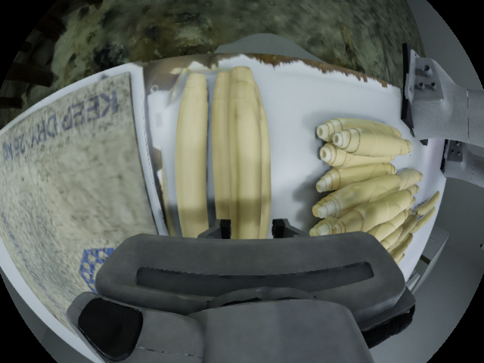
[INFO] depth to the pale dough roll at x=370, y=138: 168 millimetres
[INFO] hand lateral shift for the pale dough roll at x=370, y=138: 141 millimetres right
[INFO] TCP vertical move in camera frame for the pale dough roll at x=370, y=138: up
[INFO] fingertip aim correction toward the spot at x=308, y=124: 74 millimetres right / 102 millimetres up
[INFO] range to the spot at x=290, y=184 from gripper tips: 79 millimetres
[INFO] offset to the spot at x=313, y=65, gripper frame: 82 millimetres right / 183 millimetres up / 61 millimetres forward
